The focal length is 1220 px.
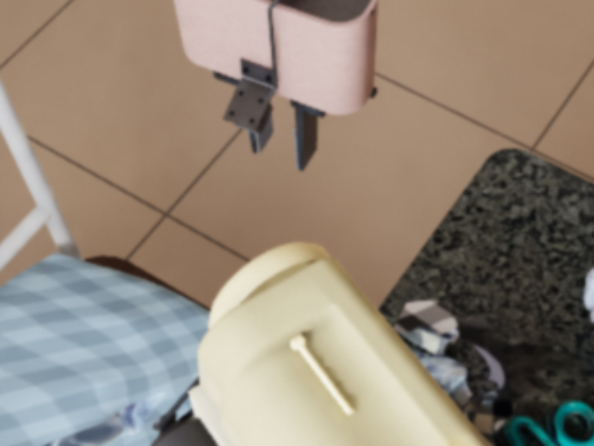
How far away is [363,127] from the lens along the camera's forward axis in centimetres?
213.7

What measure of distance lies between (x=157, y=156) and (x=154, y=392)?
0.962 meters

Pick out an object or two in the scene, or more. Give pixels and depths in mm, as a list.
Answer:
- chair [21, 235]: 1349 mm

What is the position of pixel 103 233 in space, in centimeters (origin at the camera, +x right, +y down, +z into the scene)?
(-31.8, 1.8, 203.3)

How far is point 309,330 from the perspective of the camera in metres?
0.728

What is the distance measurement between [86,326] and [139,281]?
0.286 feet

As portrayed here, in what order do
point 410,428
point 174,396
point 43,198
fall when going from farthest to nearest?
point 43,198
point 174,396
point 410,428

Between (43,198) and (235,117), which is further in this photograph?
(43,198)

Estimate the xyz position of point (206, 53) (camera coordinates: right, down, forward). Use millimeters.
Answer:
(-65, -123, 888)

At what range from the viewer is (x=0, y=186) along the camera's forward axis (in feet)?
6.877

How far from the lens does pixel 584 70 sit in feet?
7.187

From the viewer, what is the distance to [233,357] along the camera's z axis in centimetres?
71.3

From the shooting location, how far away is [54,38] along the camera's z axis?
2282 mm

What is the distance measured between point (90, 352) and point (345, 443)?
23.05 inches

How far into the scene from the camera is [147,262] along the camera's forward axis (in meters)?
1.998

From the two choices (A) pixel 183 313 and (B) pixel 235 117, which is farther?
(A) pixel 183 313

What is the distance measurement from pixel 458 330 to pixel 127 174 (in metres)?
1.165

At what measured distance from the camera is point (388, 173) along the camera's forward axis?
81.86 inches
